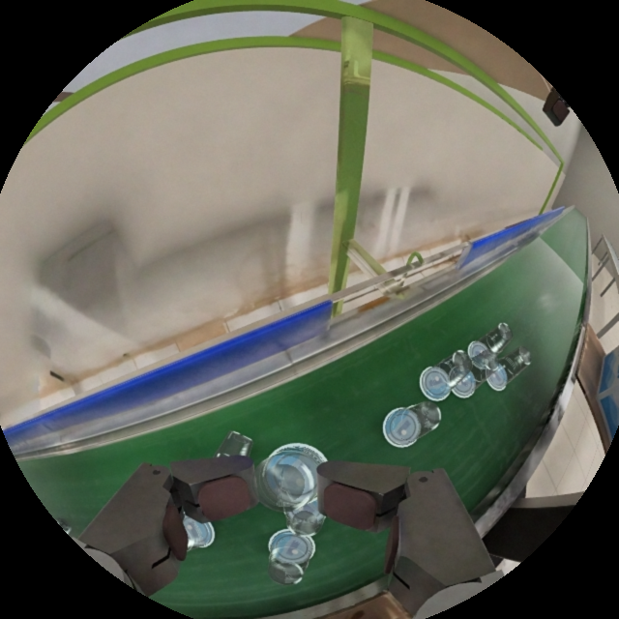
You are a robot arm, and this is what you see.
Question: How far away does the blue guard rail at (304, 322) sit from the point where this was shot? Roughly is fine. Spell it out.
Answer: thirty centimetres

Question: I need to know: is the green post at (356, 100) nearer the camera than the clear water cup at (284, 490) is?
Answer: no

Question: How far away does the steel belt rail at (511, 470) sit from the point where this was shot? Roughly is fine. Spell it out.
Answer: twenty centimetres

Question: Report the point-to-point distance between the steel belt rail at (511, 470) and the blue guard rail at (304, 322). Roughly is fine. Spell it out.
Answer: forty-four centimetres

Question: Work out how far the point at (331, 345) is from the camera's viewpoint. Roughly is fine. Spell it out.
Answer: thirty-five centimetres

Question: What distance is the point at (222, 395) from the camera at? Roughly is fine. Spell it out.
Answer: thirty-one centimetres

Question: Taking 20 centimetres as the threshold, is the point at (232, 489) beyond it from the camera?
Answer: no

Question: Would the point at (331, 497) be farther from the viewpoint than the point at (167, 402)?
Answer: no

